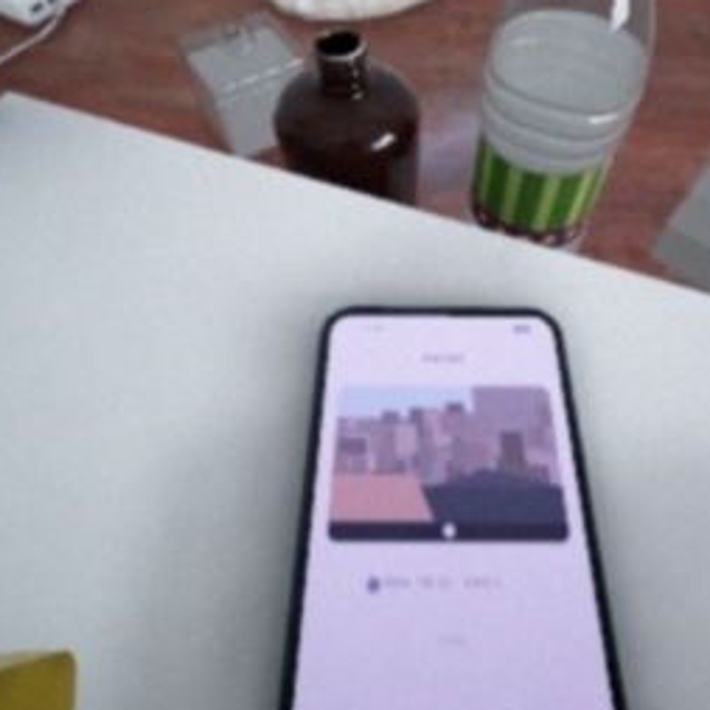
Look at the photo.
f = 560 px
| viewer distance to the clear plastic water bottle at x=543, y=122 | 0.194 metres |
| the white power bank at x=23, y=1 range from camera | 0.461 metres |
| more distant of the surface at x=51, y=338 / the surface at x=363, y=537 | the surface at x=51, y=338 |
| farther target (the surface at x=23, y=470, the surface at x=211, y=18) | the surface at x=211, y=18 |
